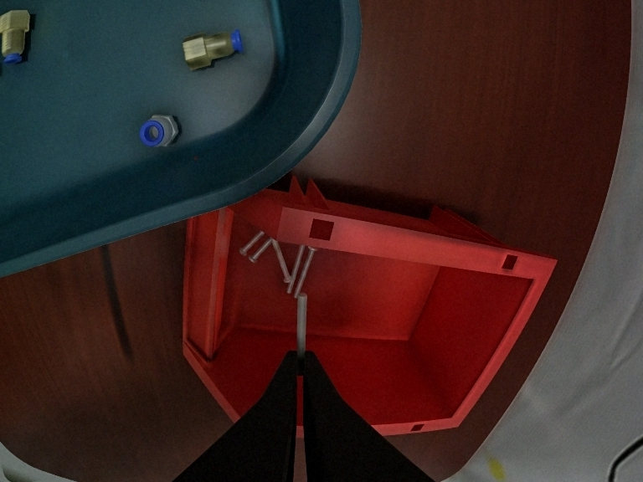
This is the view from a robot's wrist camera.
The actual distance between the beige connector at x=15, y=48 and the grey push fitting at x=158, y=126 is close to 10.0 cm.
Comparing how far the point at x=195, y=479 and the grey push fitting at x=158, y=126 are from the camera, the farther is the grey push fitting at x=158, y=126.
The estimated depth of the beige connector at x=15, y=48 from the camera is 9.0 cm.
